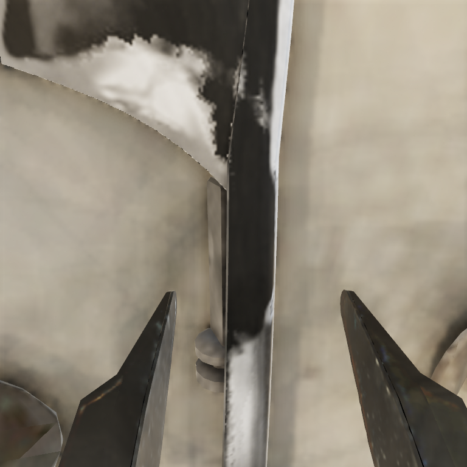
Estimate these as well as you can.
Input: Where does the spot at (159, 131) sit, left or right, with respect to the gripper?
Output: left
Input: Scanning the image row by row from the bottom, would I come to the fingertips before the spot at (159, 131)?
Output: yes
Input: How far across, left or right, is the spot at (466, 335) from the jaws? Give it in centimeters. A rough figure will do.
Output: 8 right
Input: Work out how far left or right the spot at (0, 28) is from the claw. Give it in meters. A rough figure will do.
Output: 0.05 left
